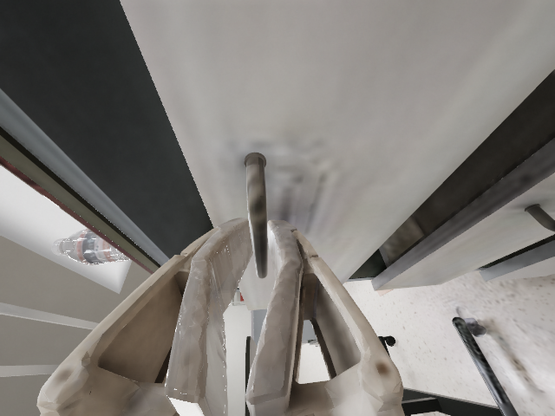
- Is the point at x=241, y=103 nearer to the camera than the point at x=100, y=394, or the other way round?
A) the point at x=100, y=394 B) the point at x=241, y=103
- A) the point at x=100, y=394
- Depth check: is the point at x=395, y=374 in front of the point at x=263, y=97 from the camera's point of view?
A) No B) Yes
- B) Yes
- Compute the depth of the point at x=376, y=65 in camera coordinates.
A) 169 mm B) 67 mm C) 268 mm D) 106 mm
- B) 67 mm
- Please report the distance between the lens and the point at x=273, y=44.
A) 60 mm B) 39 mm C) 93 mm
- A) 60 mm
